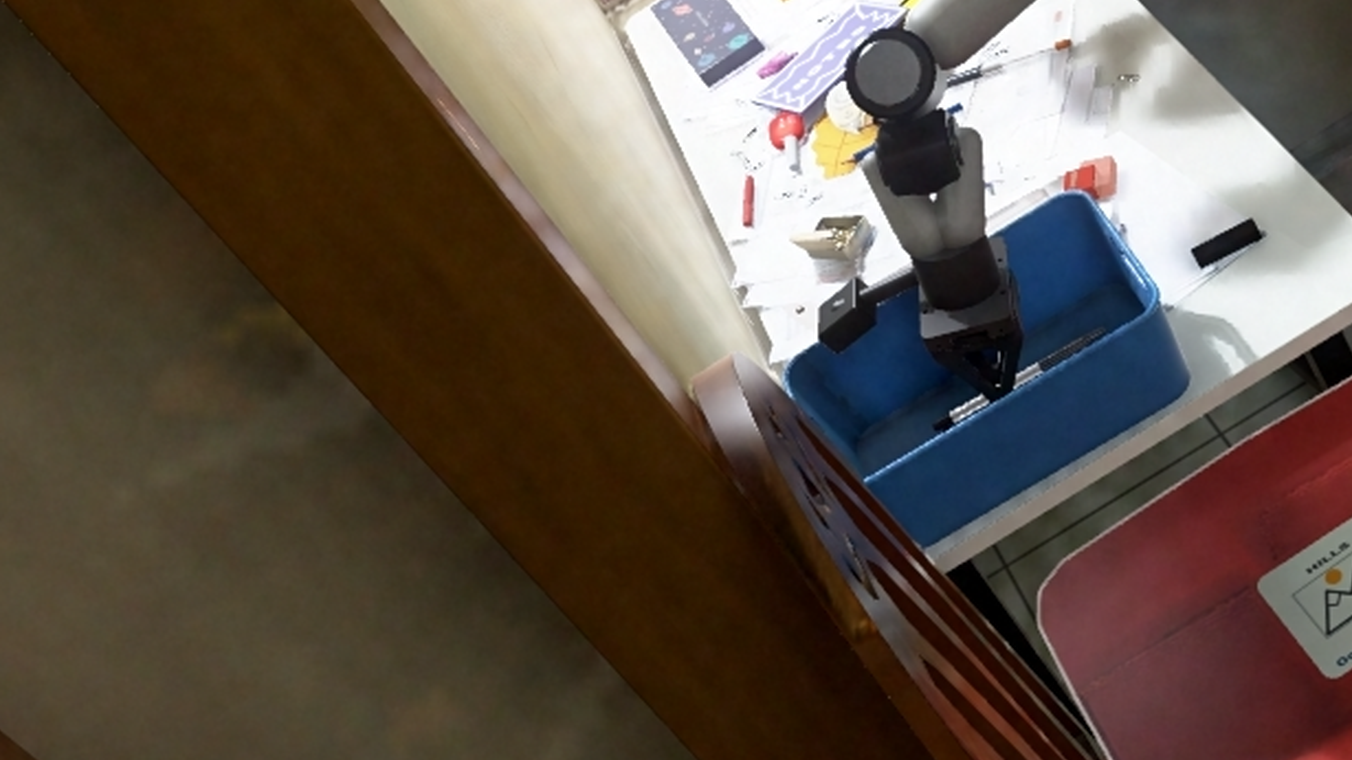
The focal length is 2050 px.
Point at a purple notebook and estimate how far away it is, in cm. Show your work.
Location: (796, 80)
Edge pixels: (774, 109), (883, 3)
Apparent size = √((883 - 774)² + (109 - 3)²) = 152 px
Real size ≈ 15.7 cm
Distance from the camera = focal length × real size / apparent size = 2050 × 15.7 / 152 = 211.7 cm
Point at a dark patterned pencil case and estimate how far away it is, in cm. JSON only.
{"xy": [717, 47], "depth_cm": 210.7}
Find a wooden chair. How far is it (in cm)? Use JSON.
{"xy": [939, 642], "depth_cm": 126.2}
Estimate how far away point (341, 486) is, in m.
1.770
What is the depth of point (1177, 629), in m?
1.444
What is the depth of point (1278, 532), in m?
1.460
